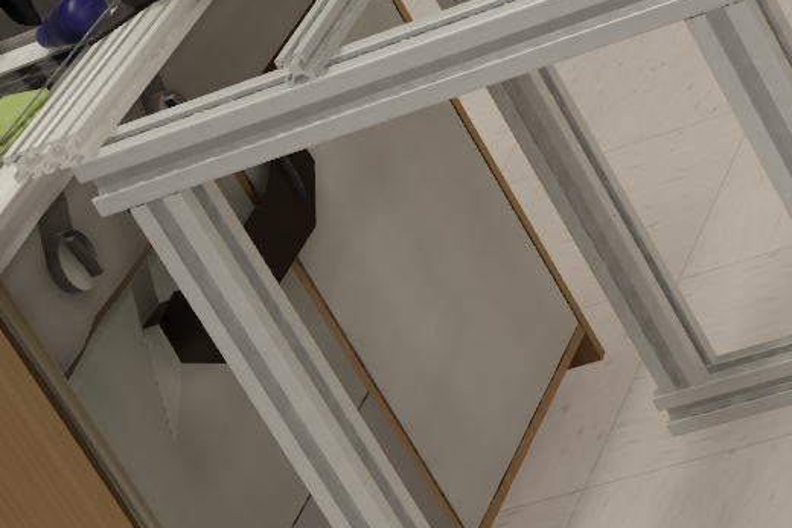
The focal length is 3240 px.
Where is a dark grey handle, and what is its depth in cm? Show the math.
Location: (84, 270)
Opposite edges: (61, 232), (84, 291)
Size in pixels = sqrt((84 - 61)^2 + (291 - 232)^2) = 63 px
Physical size ≈ 4.2 cm
Distance from the camera = focal length * physical size / size in pixels = 3240 * 4.2 / 63 = 216.0 cm
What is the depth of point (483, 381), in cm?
258.5
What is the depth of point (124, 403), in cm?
217.1
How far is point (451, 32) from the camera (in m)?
1.874
